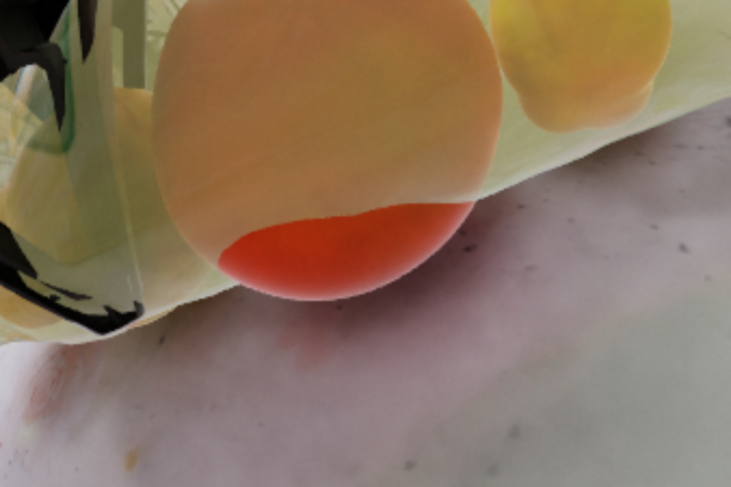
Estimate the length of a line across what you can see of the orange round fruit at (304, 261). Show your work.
Real size ≈ 3.9 cm
Edge pixels: (223, 274), (447, 239)
Size in the image = √((447 - 223)² + (274 - 239)²) = 227 px
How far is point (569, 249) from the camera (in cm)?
8.3
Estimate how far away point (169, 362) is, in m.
0.11
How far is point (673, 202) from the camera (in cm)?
7.8
